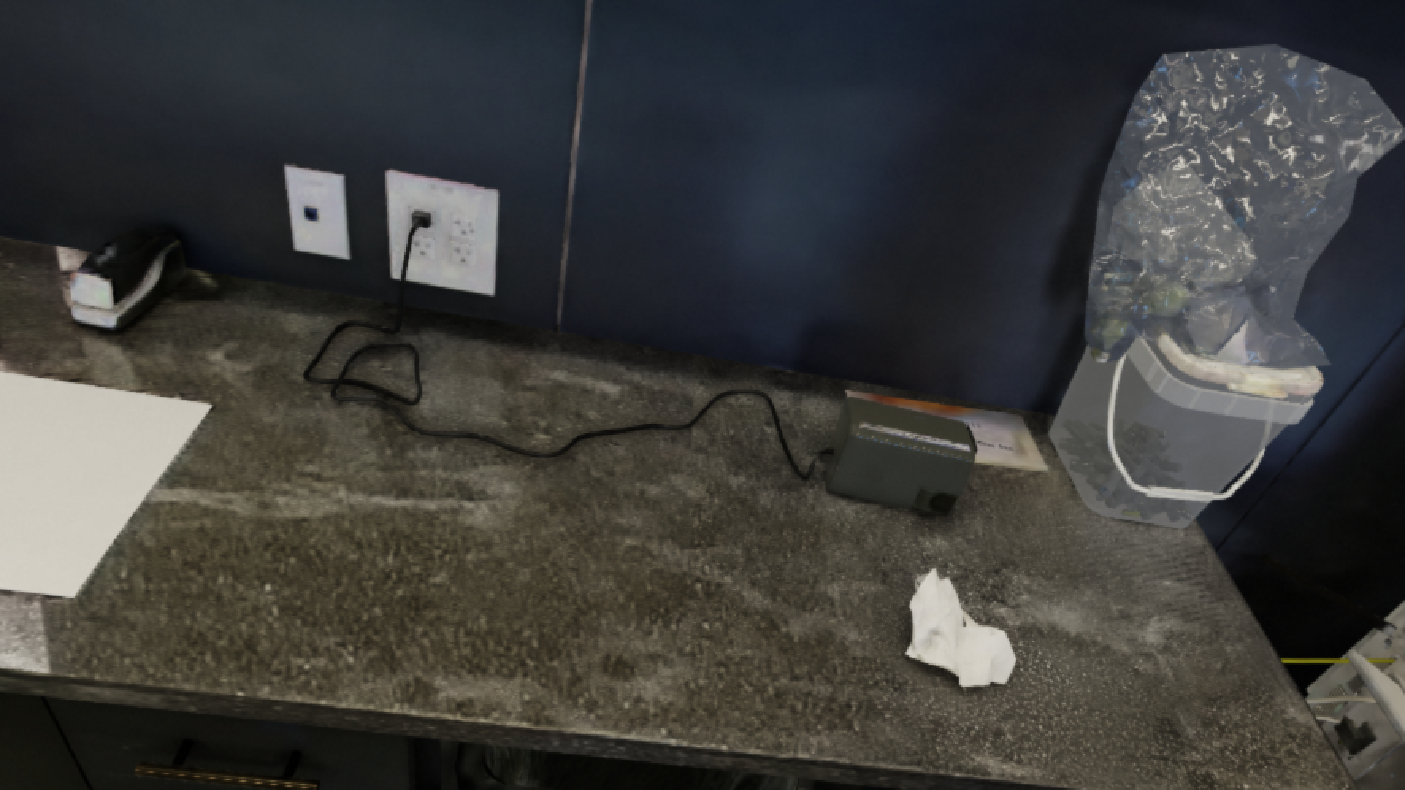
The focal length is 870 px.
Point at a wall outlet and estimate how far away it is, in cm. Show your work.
Pixel: (440, 262)
Endpoints: (387, 223), (497, 242)
Size in the image = √((497 − 387)² + (242 − 223)²) = 112 px
Actual size ≈ 14.0 cm
Depth = focal length × actual size / size in the image = 870 × 14.0 / 112 = 108.8 cm
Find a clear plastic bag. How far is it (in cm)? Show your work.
Pixel: (1209, 165)
Endpoints: (1188, 353), (1293, 51)
Size in the image = √((1293 − 1188)² + (353 − 51)²) = 320 px
Actual size ≈ 34.1 cm
Depth = focal length × actual size / size in the image = 870 × 34.1 / 320 = 92.7 cm
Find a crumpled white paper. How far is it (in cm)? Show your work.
Pixel: (976, 663)
Endpoints: (911, 600), (997, 683)
Size in the image = √((997 − 911)² + (683 − 600)²) = 120 px
Actual size ≈ 12.5 cm
Depth = focal length × actual size / size in the image = 870 × 12.5 / 120 = 90.6 cm
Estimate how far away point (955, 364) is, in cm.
125.0
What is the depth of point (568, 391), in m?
1.119
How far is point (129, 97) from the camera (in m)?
1.012
